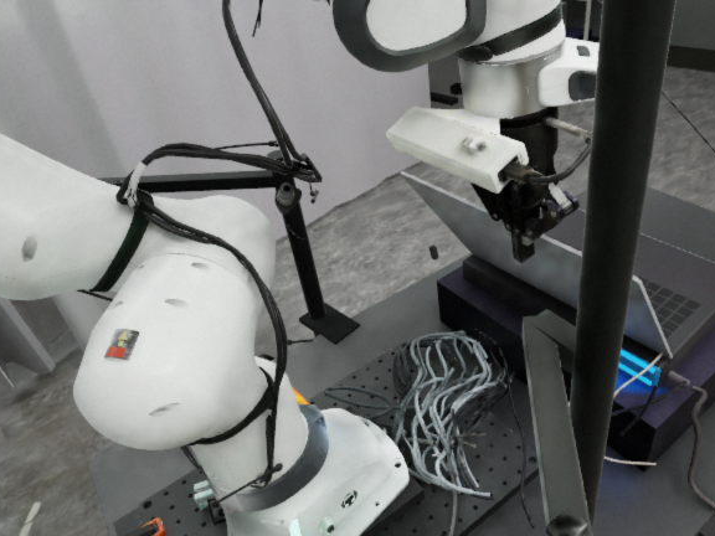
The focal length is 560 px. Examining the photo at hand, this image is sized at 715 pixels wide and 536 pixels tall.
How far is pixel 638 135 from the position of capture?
23.2 cm

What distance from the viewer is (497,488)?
0.695m

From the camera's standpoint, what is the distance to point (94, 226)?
43.9 cm

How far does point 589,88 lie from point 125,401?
0.406 metres

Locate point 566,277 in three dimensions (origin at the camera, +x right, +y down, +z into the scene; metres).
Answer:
(0.246, 0.011, 0.638)

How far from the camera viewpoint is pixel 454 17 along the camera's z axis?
0.386 metres

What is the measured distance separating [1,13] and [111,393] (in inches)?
73.23

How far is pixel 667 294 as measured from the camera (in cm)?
74.7

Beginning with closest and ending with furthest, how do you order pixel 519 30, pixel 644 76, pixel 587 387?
pixel 644 76, pixel 587 387, pixel 519 30

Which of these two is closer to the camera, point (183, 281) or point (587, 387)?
point (587, 387)

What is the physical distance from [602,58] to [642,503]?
2.062 ft

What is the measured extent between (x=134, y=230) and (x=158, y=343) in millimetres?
117

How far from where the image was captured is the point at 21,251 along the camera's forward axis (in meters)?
0.413

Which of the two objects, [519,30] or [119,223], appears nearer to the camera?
[519,30]

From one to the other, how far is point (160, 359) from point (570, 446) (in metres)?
0.262

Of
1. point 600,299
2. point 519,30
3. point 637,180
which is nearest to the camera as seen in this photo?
point 637,180

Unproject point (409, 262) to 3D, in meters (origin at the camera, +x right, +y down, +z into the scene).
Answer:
(0.237, -0.025, 2.515)

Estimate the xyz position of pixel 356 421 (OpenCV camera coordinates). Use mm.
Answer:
(0, 190, 693)

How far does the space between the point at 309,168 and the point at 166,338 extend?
166mm

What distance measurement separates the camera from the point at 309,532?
612 mm

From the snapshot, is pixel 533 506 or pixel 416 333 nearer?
pixel 533 506

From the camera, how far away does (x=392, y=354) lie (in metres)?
0.916

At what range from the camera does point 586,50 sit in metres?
0.440
